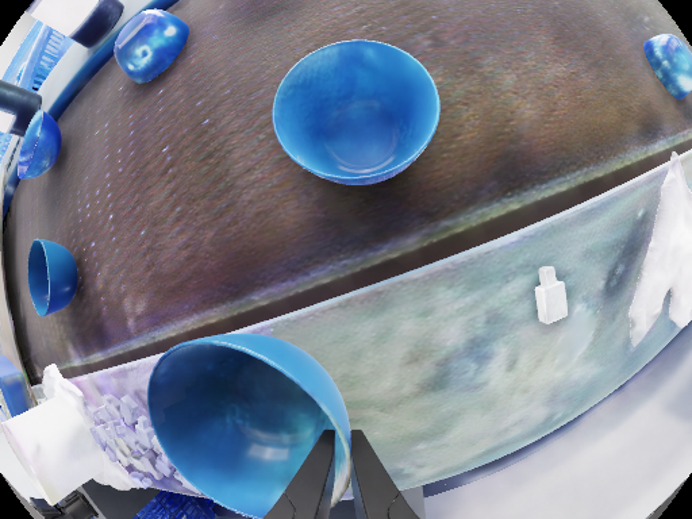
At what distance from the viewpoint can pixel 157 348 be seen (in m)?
0.207

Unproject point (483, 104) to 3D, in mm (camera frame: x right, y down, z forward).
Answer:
(100, -113, 166)

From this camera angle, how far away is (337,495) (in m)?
0.078

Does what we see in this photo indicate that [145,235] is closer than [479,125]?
No

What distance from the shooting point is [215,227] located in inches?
7.66

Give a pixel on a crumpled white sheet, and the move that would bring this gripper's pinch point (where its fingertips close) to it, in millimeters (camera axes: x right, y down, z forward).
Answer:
(70,392), offset (-330, 93, 99)

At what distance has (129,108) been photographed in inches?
8.34

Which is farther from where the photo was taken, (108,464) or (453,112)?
(108,464)

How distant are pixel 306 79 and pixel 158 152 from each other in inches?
6.27

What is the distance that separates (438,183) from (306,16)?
0.192 meters

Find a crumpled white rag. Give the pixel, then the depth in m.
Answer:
(650, 295), 0.120 m

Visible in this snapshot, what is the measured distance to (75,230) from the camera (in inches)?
8.93

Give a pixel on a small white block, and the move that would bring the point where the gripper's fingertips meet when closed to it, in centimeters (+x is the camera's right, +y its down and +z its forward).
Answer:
(552, 288), offset (11.9, -5.1, 3.6)

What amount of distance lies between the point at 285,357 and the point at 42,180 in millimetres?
533

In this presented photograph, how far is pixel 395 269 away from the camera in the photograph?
0.178 metres

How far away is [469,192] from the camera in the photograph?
0.170 m

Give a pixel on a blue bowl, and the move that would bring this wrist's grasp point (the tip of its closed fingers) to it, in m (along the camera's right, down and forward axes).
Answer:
(358, 89), offset (0.011, -0.183, 0.073)

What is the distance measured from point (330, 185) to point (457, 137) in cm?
9.5

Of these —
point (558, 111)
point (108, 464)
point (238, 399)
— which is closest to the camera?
point (238, 399)

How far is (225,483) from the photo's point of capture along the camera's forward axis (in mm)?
95

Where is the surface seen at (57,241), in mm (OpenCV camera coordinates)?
(-395, -25, 236)
